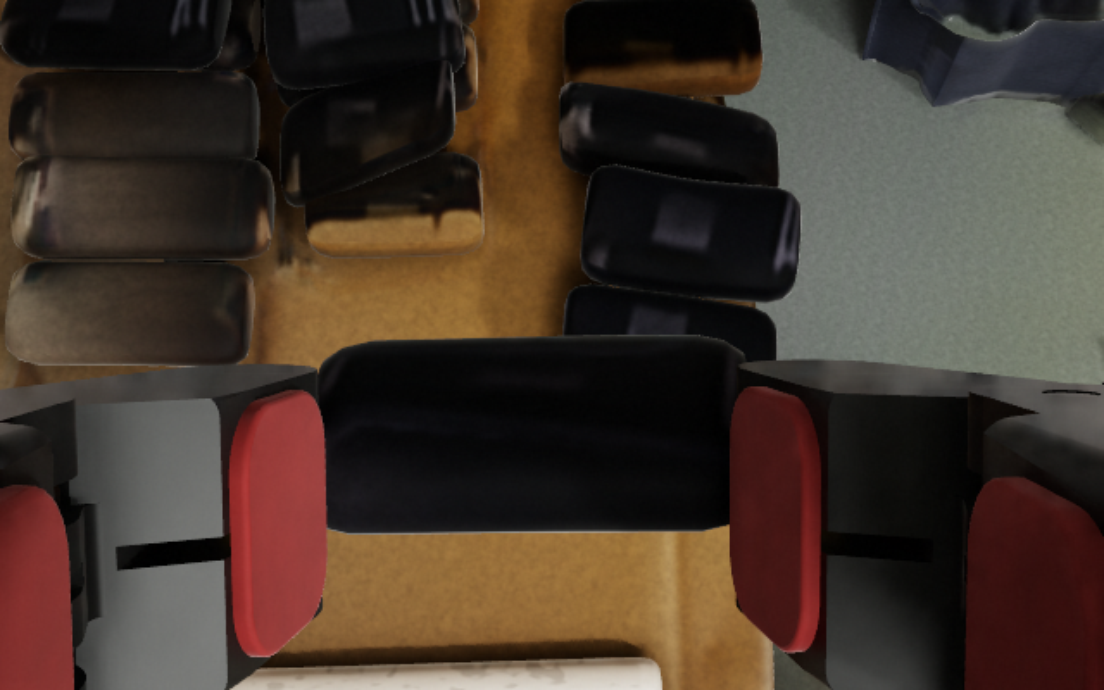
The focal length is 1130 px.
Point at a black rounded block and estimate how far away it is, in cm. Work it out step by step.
Pixel: (399, 119)
Edge pixels: (279, 160), (455, 95)
Apparent size = √((455 - 279)² + (160 - 95)²) = 188 px
True size ≈ 6.9 cm
Distance from the camera = focal length · true size / apparent size = 1130 · 6.9 / 188 = 41.5 cm
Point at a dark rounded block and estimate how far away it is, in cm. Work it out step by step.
Pixel: (83, 121)
Edge pixels: (10, 115), (258, 115)
Apparent size = 258 - 10 = 248 px
True size ≈ 8.9 cm
Distance from the camera = focal length · true size / apparent size = 1130 · 8.9 / 248 = 40.6 cm
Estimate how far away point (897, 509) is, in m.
0.14
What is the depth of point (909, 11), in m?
0.74
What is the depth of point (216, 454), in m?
0.14
